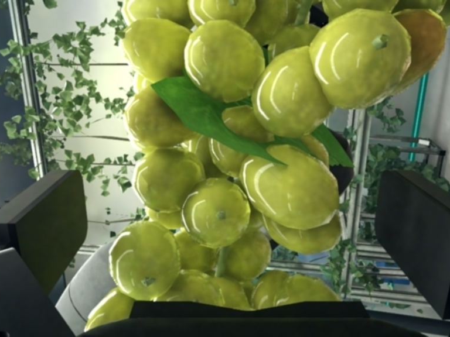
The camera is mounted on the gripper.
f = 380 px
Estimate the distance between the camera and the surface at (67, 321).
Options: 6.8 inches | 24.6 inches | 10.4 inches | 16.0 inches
16.0 inches
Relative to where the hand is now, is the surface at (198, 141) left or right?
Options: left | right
left
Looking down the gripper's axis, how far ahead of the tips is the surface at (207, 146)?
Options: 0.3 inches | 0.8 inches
0.3 inches
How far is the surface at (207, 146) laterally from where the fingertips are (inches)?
0.3 inches left.
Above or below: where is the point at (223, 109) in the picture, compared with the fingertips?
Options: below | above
above
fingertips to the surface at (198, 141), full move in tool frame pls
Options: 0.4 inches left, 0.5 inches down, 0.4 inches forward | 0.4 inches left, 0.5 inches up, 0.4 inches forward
0.4 inches left, 0.5 inches up, 0.4 inches forward
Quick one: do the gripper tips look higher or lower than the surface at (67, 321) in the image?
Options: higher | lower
higher
